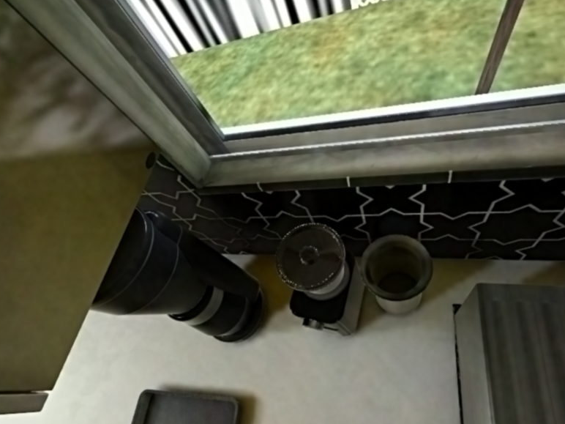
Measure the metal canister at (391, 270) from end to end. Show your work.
True size: about 12.9 cm
Edge pixels: (361, 256), (426, 287)
Apparent size = sqrt((426 - 361)^2 + (287 - 256)^2) = 72 px
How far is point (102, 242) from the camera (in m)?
0.370
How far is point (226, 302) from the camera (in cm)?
63.2
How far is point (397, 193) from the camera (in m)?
0.483
